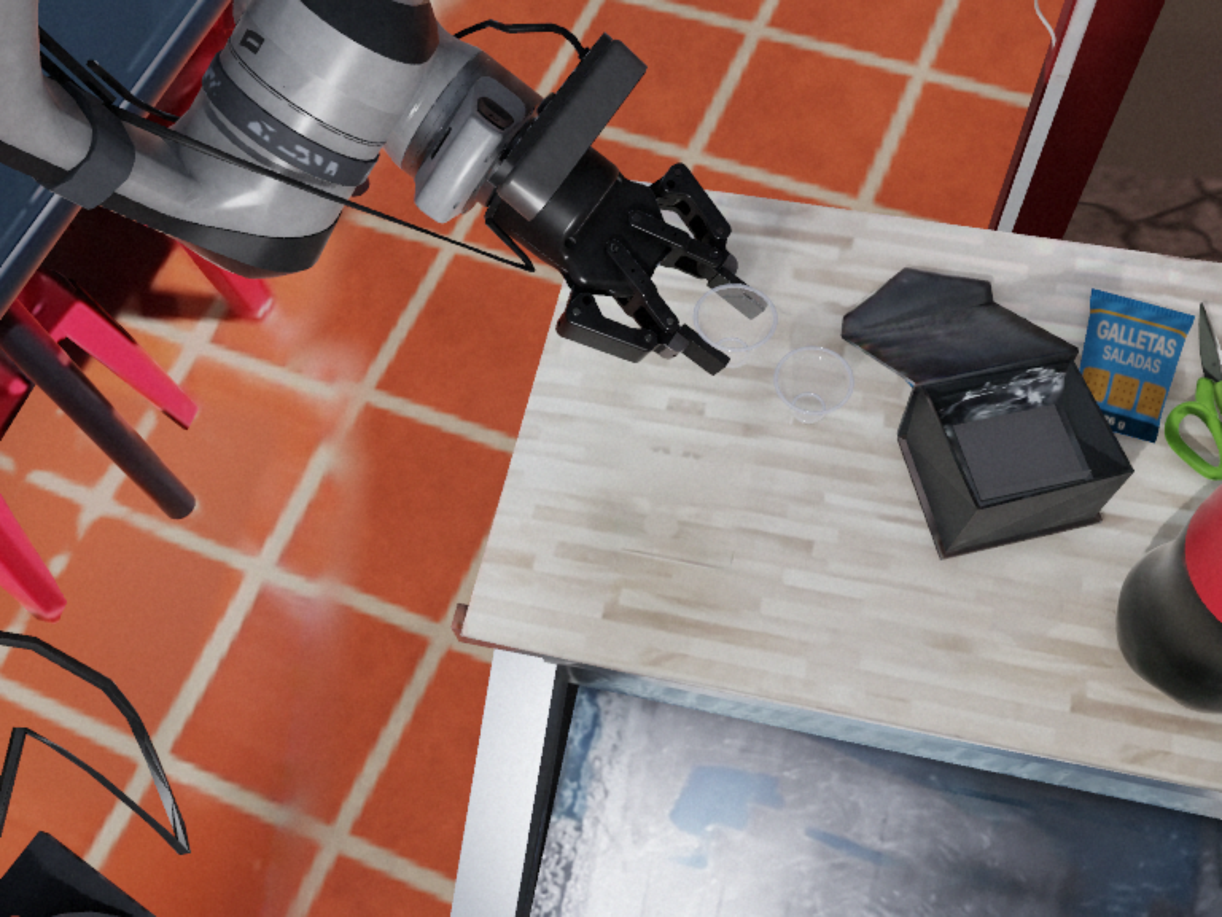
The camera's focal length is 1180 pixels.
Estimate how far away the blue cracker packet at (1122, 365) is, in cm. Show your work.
Real size: about 6.2 cm
Edge pixels: (1082, 354), (1172, 379)
Apparent size = sqrt((1172 - 1082)^2 + (379 - 354)^2) = 93 px
Distance = focal length * real size / apparent size = 1180 * 6.2 / 93 = 78.7 cm
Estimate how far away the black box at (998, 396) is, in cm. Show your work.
Real size: about 12.3 cm
Edge pixels: (897, 442), (1075, 363)
Apparent size = sqrt((1075 - 897)^2 + (442 - 363)^2) = 195 px
Distance = focal length * real size / apparent size = 1180 * 12.3 / 195 = 74.4 cm
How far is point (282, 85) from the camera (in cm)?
59.8
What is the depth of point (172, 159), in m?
0.61
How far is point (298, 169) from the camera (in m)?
0.62
